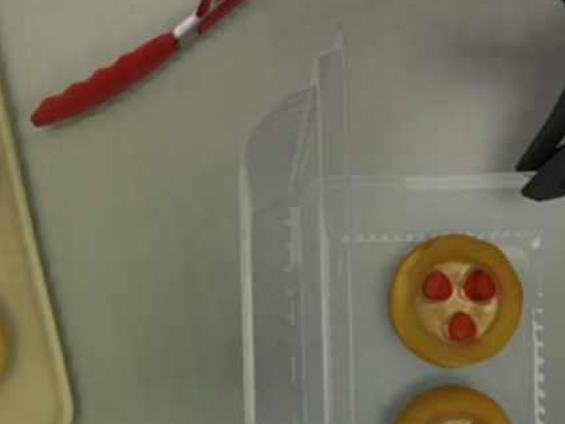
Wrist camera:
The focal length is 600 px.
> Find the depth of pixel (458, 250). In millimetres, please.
About 336 millimetres from the camera.
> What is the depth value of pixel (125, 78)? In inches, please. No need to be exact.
That's 13 inches.
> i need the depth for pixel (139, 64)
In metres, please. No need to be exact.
Estimated at 0.33 metres.
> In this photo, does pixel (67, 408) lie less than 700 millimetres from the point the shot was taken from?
yes
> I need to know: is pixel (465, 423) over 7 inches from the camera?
yes
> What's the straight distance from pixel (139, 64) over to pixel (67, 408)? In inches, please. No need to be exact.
About 8 inches.
